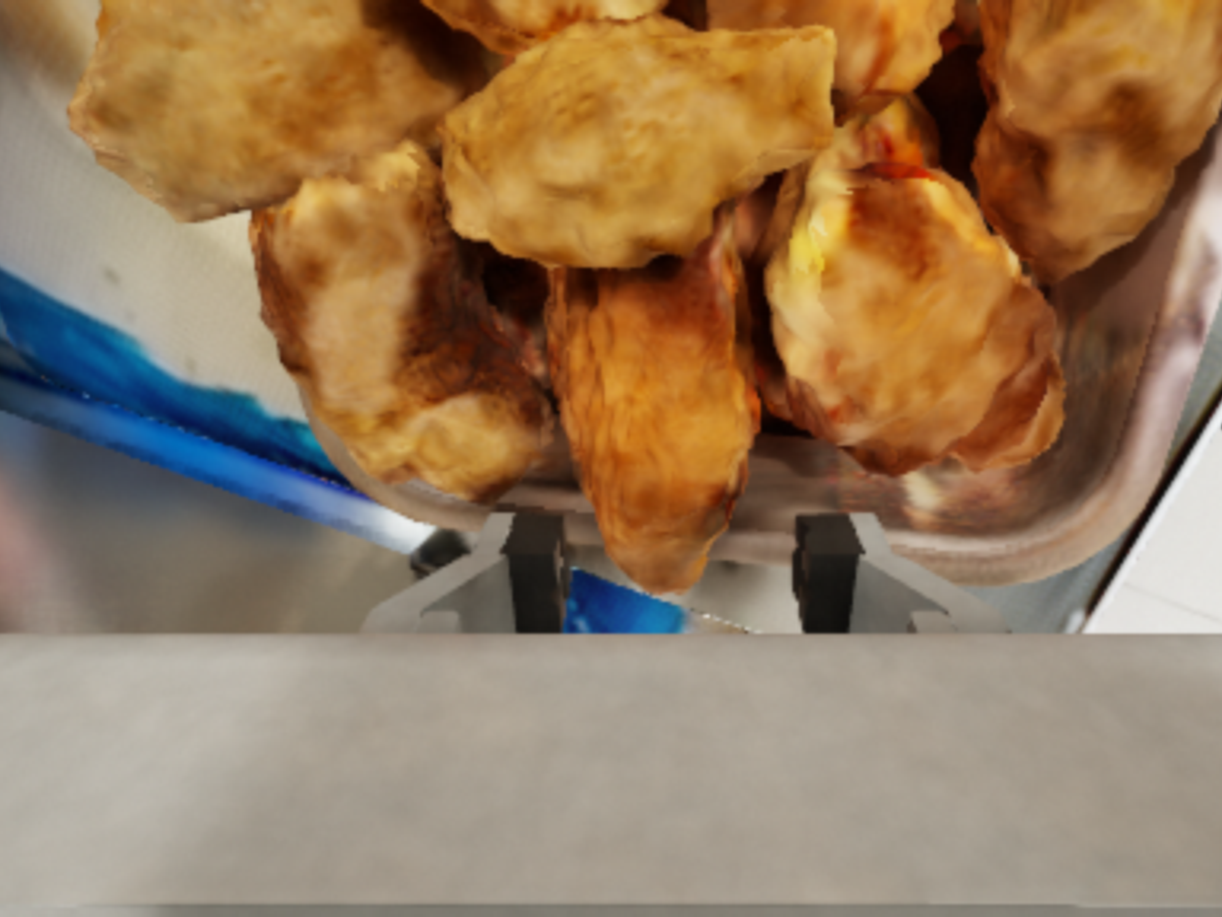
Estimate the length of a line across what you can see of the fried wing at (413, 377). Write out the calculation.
Actual span ≈ 7.7 cm
Opposite edges: (320, 178), (471, 502)
Span in pixels = sqrt((471 - 320)^2 + (502 - 178)^2) = 357 px
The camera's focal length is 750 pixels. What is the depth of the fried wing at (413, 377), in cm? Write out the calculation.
Distance from the camera = focal length * actual span / span in pixels = 750 * 7.7 / 357 = 16.2 cm
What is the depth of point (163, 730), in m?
0.082
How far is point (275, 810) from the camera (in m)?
0.074
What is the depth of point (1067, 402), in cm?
17.4
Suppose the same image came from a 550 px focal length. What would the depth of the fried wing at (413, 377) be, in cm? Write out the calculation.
Distance from the camera = focal length * actual span / span in pixels = 550 * 7.7 / 357 = 11.9 cm
